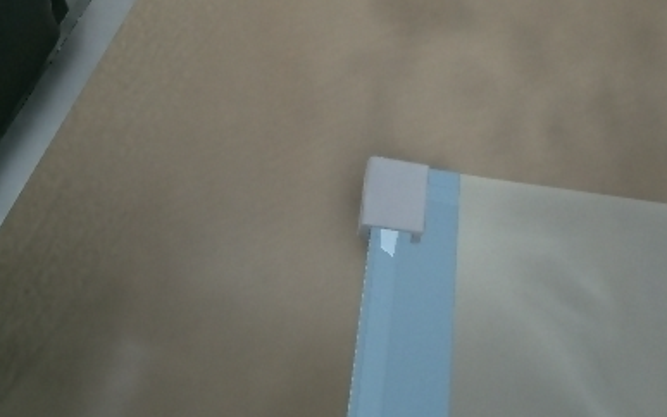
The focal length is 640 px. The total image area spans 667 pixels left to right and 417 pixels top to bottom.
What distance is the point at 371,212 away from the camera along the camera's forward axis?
0.369ft

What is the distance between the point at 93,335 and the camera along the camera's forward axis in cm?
11.0

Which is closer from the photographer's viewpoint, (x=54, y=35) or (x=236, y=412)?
(x=236, y=412)

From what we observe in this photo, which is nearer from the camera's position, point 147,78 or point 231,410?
point 231,410

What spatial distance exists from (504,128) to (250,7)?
0.062 m

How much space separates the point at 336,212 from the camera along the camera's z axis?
121 mm

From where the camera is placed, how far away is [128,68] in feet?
0.440

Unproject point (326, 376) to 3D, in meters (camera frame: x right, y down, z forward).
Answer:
(-0.001, 0.028, 0.108)

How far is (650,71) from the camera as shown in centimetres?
14.0

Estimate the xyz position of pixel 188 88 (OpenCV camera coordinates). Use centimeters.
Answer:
(-2.9, -2.4, 13.3)

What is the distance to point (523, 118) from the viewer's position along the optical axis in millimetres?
133

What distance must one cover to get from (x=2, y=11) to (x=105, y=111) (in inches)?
1.03

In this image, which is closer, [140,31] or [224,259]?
[224,259]

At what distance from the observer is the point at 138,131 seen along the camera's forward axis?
12.8 cm

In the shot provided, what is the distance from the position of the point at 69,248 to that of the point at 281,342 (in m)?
0.041

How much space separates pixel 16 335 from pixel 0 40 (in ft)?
0.178

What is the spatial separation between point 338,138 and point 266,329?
41 millimetres

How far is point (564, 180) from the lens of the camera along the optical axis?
12.7cm

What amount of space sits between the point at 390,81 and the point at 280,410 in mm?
70

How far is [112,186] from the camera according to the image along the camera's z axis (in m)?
0.122

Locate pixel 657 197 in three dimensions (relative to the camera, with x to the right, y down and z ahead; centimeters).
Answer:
(6.6, -0.2, 12.6)
